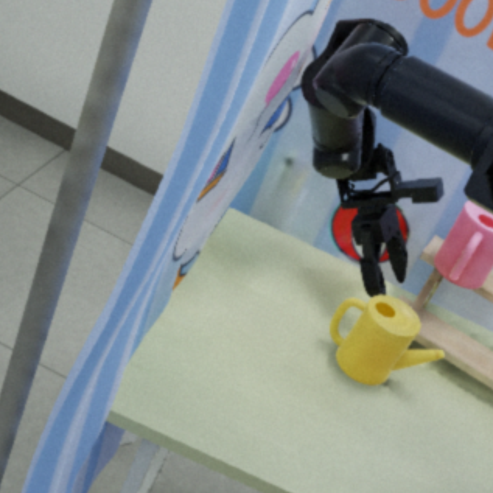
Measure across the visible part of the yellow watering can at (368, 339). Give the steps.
Real size ≈ 14.6 cm
Edges: (336, 353), (418, 318)
Size in pixels = sqrt((418 - 336)^2 + (353 - 318)^2) = 89 px
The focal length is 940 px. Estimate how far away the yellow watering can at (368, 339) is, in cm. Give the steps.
Depth = focal length * real size / size in pixels = 940 * 14.6 / 89 = 154.2 cm
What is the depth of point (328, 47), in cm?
132.3
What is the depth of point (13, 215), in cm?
268.9
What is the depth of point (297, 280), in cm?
167.9
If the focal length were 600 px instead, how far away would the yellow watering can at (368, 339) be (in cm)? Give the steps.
Depth = focal length * real size / size in pixels = 600 * 14.6 / 89 = 98.4 cm
